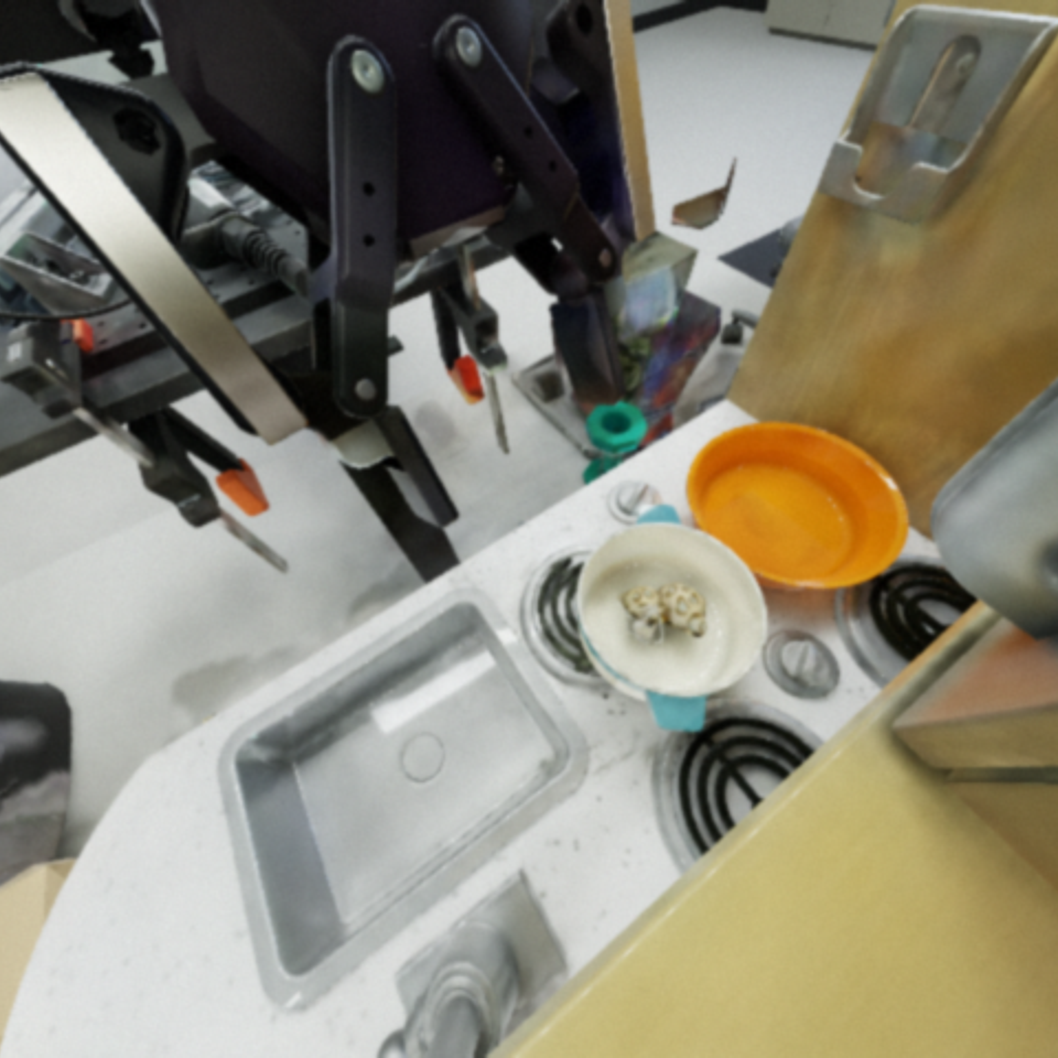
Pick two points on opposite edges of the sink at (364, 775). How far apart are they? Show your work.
Physical span ≈ 18.8 cm
Edge pixels: (303, 685), (445, 894)
Span in pixels = √((445 - 303)² + (894 - 685)²) = 253 px
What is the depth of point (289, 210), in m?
0.093
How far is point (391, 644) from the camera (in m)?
0.362
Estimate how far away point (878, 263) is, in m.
0.299
